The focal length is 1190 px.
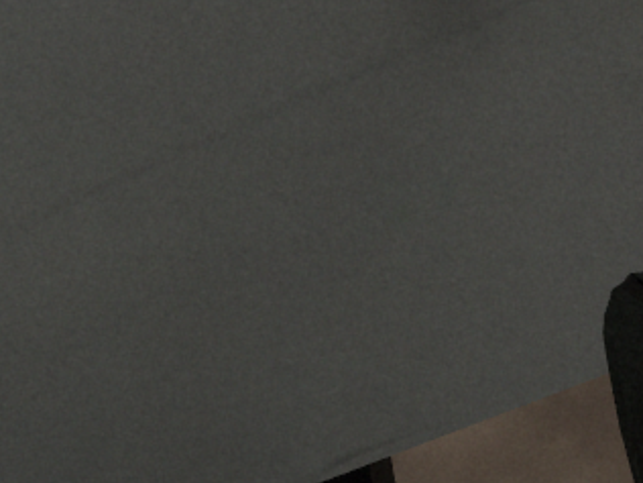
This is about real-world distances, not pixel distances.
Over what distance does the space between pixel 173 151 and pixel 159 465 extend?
0.096 metres

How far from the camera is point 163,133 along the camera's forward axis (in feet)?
0.947

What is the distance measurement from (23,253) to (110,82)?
0.053 metres

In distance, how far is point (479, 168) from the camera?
0.298 meters

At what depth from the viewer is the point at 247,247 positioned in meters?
0.305

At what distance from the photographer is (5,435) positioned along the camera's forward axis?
0.328 meters

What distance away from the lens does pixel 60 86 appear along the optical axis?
0.281 metres

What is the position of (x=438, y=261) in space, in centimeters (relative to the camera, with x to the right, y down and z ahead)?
(3.0, 0.5, 31.0)

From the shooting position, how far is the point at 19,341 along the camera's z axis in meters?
0.314

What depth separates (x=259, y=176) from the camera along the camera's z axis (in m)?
0.296

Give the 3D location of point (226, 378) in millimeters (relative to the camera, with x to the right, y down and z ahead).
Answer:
(-26, 37, 323)

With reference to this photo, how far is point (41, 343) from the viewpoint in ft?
1.032

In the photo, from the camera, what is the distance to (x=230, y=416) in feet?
1.081

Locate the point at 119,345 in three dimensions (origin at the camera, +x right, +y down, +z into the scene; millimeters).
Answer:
(-54, 28, 316)
